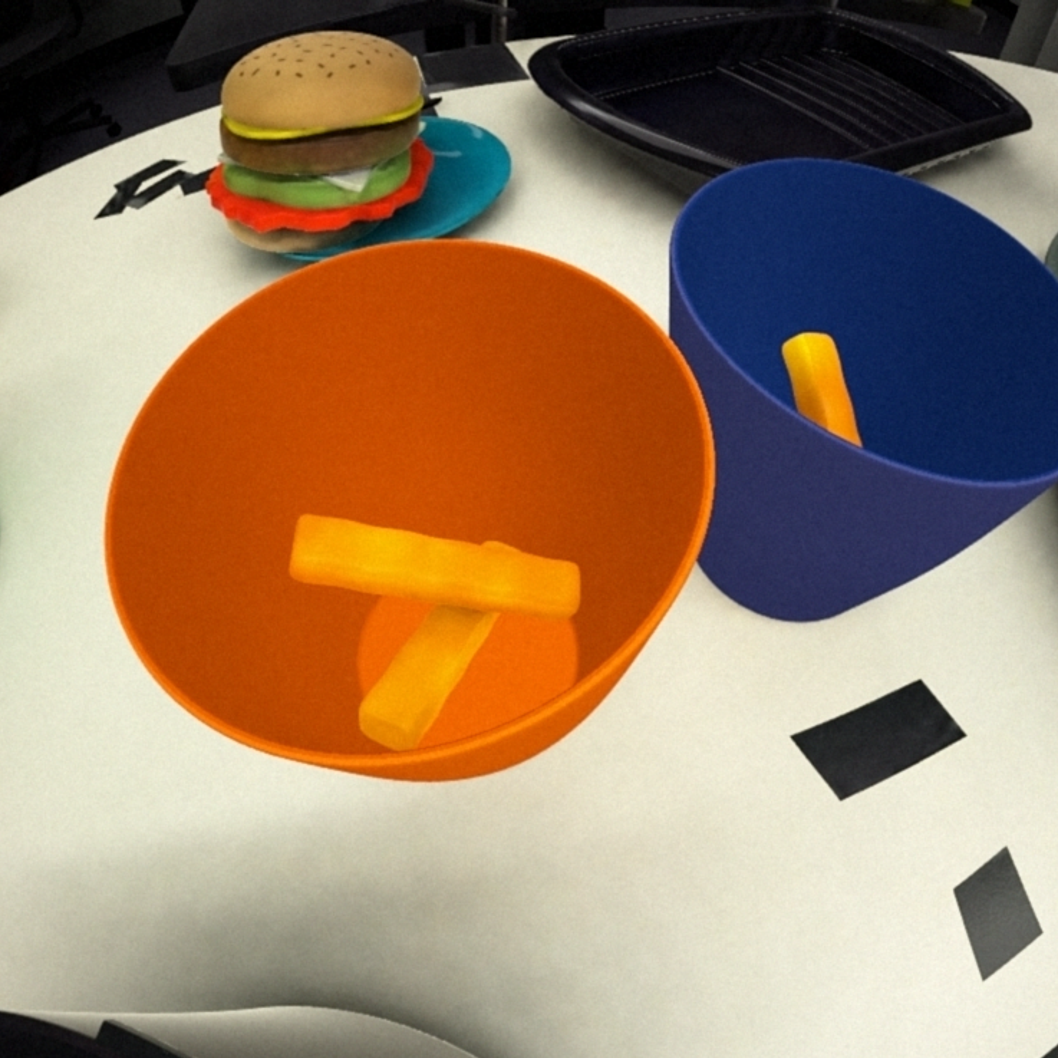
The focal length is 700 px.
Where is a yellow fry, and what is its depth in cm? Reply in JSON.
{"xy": [450, 574], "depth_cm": 12.2}
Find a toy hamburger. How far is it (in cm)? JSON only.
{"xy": [361, 104], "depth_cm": 16.3}
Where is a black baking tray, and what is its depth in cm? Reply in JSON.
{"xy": [859, 71], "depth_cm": 31.5}
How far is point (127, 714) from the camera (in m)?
0.14
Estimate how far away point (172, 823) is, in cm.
12.5
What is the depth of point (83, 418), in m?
0.17
